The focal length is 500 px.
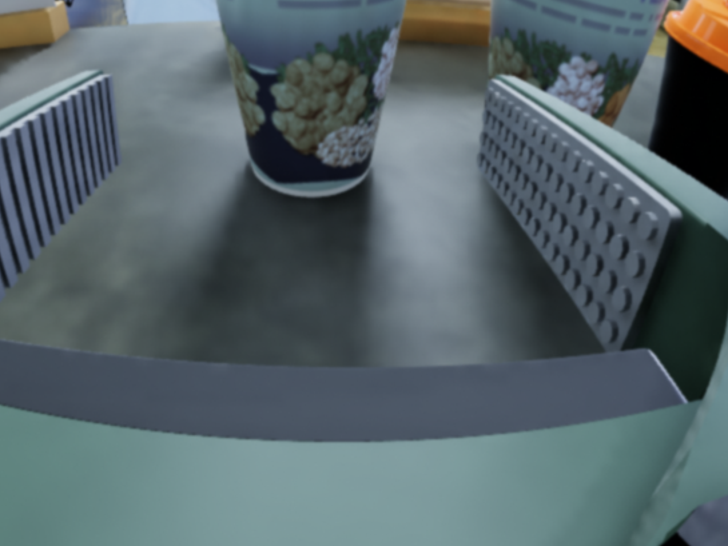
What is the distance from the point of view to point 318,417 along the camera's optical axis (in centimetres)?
2.4

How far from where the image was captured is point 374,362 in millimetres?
161

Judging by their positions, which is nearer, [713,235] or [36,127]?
[713,235]

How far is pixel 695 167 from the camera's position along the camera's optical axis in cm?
22.5

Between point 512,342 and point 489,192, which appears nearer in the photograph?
point 512,342

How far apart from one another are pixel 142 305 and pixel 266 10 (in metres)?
0.11

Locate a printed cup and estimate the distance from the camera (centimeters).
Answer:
(314,16), 14.5 centimeters

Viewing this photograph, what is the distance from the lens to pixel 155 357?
0.502 feet

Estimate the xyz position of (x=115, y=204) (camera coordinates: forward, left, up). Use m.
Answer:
(0.201, 0.110, 0.028)

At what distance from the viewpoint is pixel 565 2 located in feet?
0.50

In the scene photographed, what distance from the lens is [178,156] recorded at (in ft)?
0.75

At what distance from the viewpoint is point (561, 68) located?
6.82 inches

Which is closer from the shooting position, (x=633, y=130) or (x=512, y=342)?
(x=512, y=342)

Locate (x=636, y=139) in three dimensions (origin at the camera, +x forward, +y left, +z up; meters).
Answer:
(0.278, -0.176, 0.077)

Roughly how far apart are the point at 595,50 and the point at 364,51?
0.09m

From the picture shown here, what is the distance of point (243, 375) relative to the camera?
0.03 m

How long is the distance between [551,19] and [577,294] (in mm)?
138

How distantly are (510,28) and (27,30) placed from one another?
388 mm
